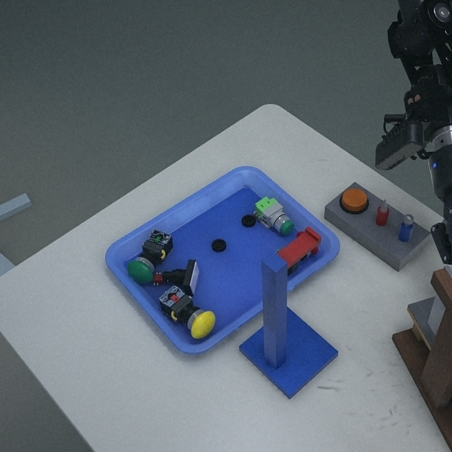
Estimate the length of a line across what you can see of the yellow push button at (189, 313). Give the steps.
Actual size ~ 8.5 cm
Endpoints: (164, 293), (210, 331)
Size in the image = sqrt((210 - 164)**2 + (331 - 293)**2) = 60 px
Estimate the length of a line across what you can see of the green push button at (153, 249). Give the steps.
Actual size ~ 8.6 cm
Endpoints: (134, 279), (166, 232)
Size in the image = sqrt((166 - 134)**2 + (279 - 232)**2) = 57 px
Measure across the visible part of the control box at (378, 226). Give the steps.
Actual size ~ 14.8 cm
Endpoints: (336, 196), (417, 254)
Size in the image = sqrt((417 - 336)**2 + (254 - 196)**2) = 100 px
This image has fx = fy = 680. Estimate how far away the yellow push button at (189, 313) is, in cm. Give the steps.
Distance = focal length * actual size / size in the image = 680 * 8.5 / 60 = 96.3 cm
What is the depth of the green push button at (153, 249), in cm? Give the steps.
Distance = focal length * actual size / size in the image = 680 * 8.6 / 57 = 102.6 cm
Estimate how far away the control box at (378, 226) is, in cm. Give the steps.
Distance = focal length * actual size / size in the image = 680 * 14.8 / 100 = 100.6 cm
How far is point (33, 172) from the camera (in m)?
2.138
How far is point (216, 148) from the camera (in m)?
1.152
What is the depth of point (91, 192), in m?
2.073
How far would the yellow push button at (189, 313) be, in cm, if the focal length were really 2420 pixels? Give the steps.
Distance = focal length * actual size / size in the image = 2420 * 8.5 / 60 = 342.8 cm
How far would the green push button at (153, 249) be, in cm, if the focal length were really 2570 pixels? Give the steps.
Distance = focal length * actual size / size in the image = 2570 * 8.6 / 57 = 387.8 cm
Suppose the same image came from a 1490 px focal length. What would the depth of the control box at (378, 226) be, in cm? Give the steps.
Distance = focal length * actual size / size in the image = 1490 * 14.8 / 100 = 220.5 cm
